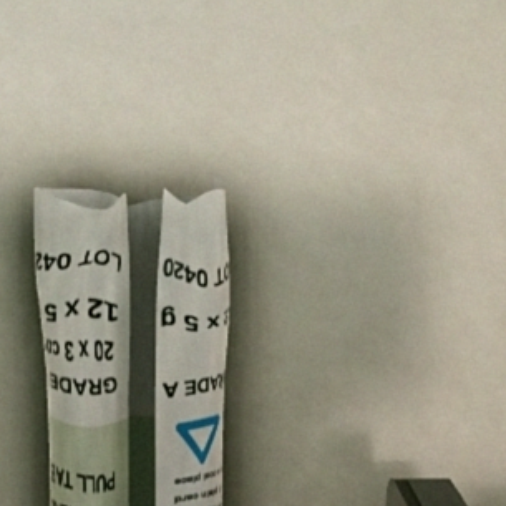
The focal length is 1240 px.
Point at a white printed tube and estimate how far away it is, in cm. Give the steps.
Pixel: (105, 327)
Edges: (45, 353), (225, 353)
Size in the image = 225 − 45 = 180 px
Physical size ≈ 2.6 cm
Distance from the camera = focal length × physical size ÷ size in the image = 1240 × 2.6 ÷ 180 = 17.9 cm
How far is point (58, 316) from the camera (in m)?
0.178
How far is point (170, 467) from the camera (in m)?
0.177
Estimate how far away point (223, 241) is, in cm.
17.7
